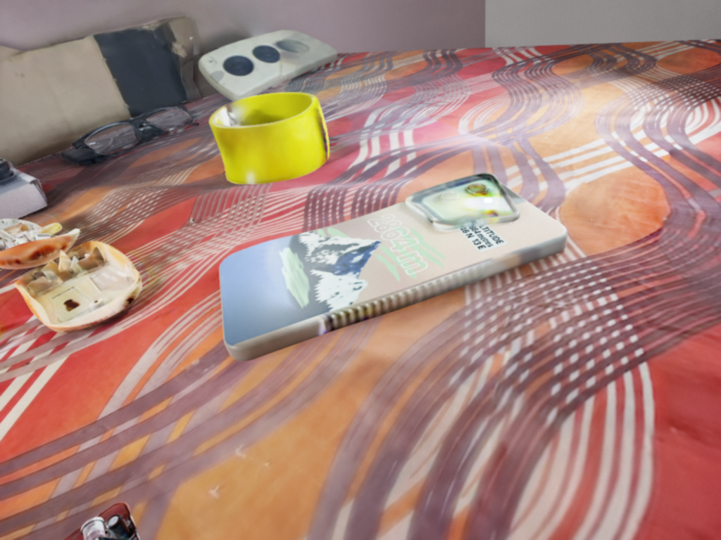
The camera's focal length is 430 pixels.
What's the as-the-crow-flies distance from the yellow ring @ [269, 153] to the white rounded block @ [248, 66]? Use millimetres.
My estimate is 379 mm.
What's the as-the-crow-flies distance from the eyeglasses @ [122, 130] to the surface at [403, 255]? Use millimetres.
My estimate is 443 mm.
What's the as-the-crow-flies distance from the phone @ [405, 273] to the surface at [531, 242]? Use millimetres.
My estimate is 62 mm.
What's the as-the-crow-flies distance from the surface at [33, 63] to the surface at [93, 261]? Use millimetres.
My estimate is 414 mm.
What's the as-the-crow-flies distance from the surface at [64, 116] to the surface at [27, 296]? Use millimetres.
My estimate is 419 mm.
